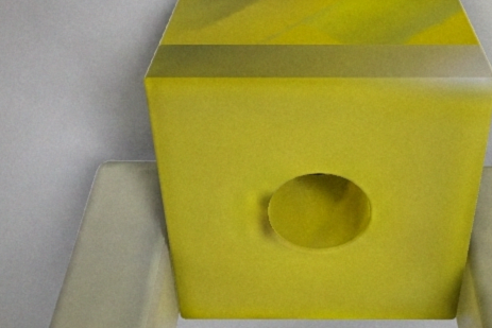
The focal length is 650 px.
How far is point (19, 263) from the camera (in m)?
0.155
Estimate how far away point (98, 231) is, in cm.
11.0
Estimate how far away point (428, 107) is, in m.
0.092
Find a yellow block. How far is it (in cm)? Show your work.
Position in the image: (242, 151)
Edges: (159, 182), (480, 182)
Apparent size = 480 − 159 = 321 px
True size ≈ 4.9 cm
Distance from the camera = focal length × true size / apparent size = 650 × 4.9 / 321 = 9.9 cm
